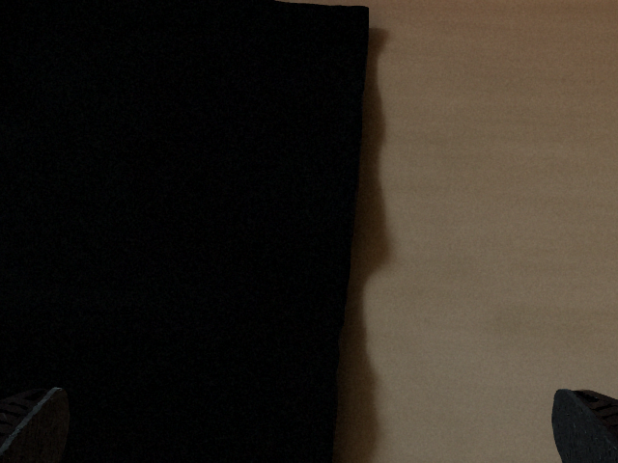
**what is distance of the point at 87,55 to the camera
In inches, please. Just the number.**
12.7

**What distance is there between the point at 516,329 and the point at 260,274? In inches, please. Just the number.**
3.3

**what is distance between the point at 357,449 and the point at 522,68
In inches, please. Just the number.**
7.1

**I need to know which is nearer the camera, the point at 357,449 or the point at 522,68.**
point at 357,449

